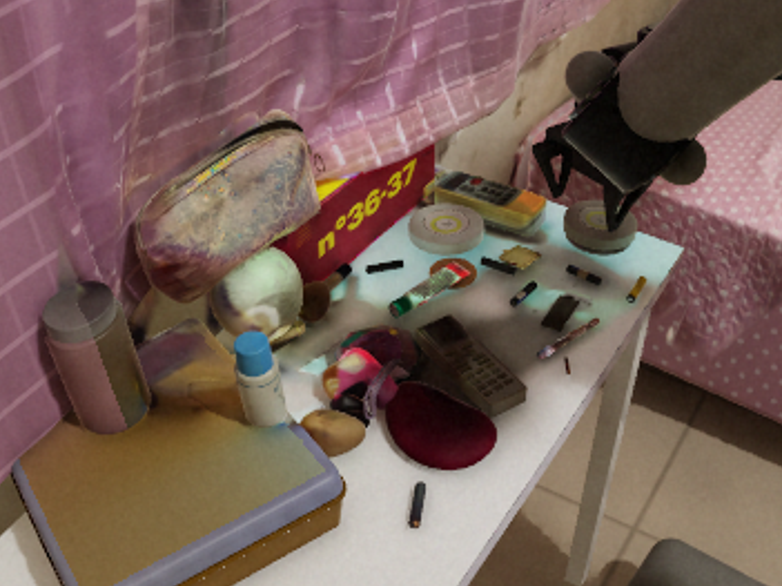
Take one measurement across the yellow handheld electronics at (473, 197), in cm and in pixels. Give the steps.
Actual size ≈ 15.0 cm
Endpoints: (434, 185), (545, 219)
Apparent size = √((545 - 434)² + (219 - 185)²) = 116 px
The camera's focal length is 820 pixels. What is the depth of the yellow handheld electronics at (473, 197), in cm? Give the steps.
Depth = focal length · actual size / apparent size = 820 · 15.0 / 116 = 106.0 cm
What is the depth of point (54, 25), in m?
0.500
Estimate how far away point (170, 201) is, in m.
0.672
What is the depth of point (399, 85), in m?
0.926
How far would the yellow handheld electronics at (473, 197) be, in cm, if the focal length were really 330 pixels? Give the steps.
Depth = focal length · actual size / apparent size = 330 · 15.0 / 116 = 42.7 cm
